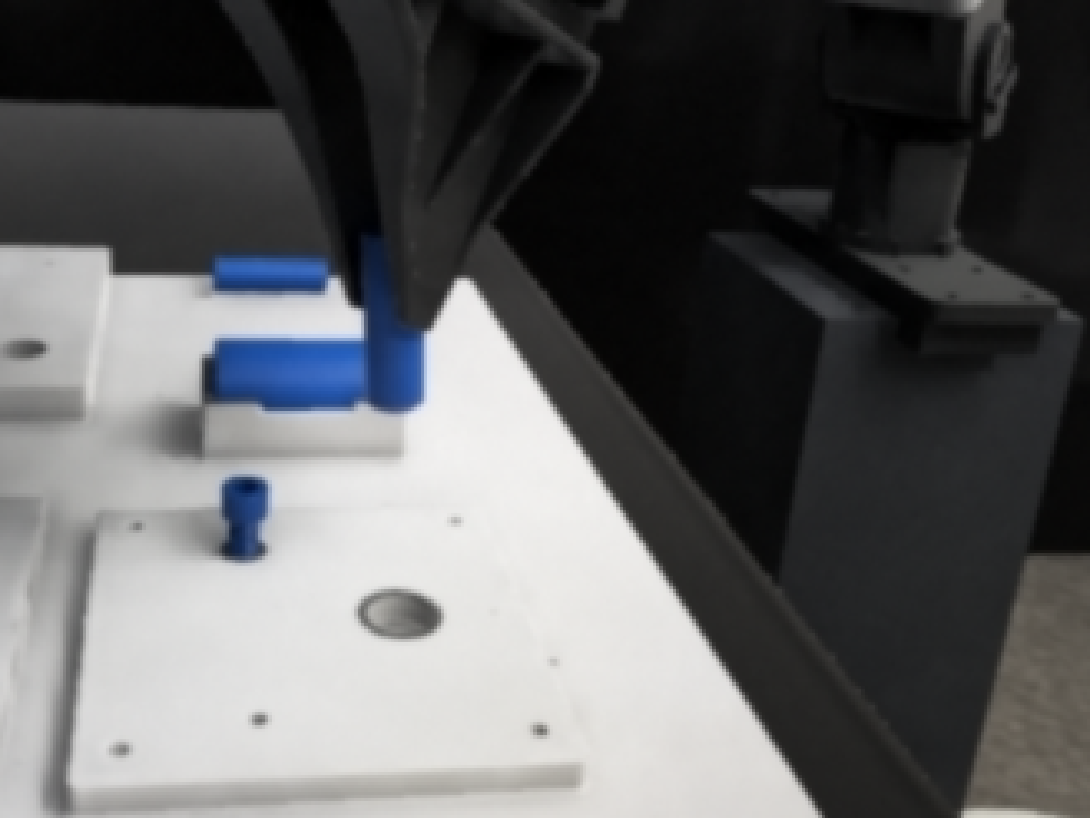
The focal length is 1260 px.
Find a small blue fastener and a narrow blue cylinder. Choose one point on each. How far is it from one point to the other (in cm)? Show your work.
Small blue fastener: at (250, 498), depth: about 32.8 cm
Narrow blue cylinder: at (270, 269), depth: about 55.1 cm
Difference across the image: about 5.7 cm
Depth difference = 55.1 - 32.8 = 22.3 cm
Distance = sqrt(difference across the image^2 + depth difference^2) = sqrt(5.7^2 + 22.3^2) = 23.0 cm
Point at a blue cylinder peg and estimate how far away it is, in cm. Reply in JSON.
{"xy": [382, 372], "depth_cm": 32.4}
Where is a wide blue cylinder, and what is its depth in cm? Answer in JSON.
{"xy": [246, 369], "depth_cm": 40.4}
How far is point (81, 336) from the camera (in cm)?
46.0
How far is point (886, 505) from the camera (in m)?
0.640
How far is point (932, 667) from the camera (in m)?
0.678
